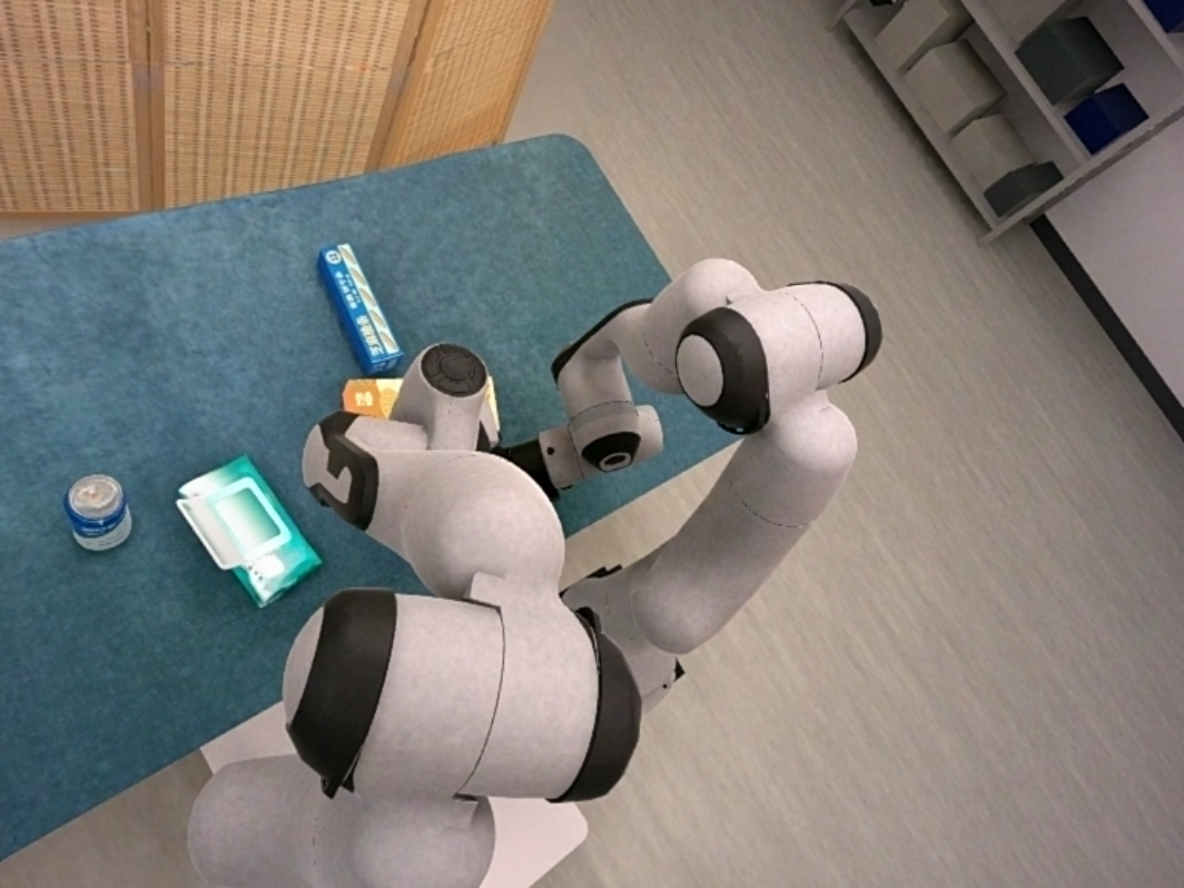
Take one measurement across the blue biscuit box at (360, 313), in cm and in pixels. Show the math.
Actual span ~ 21.3 cm
Edge pixels: (329, 248), (387, 369)
Span in the image = sqrt((387 - 329)**2 + (369 - 248)**2) = 134 px
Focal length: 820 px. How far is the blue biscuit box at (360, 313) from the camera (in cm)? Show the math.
Depth = focal length * actual span / span in the image = 820 * 21.3 / 134 = 130.3 cm
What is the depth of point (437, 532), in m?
0.53
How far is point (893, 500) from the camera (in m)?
2.76
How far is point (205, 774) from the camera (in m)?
1.63
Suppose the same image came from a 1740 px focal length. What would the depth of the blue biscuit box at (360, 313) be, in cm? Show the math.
Depth = focal length * actual span / span in the image = 1740 * 21.3 / 134 = 276.6 cm
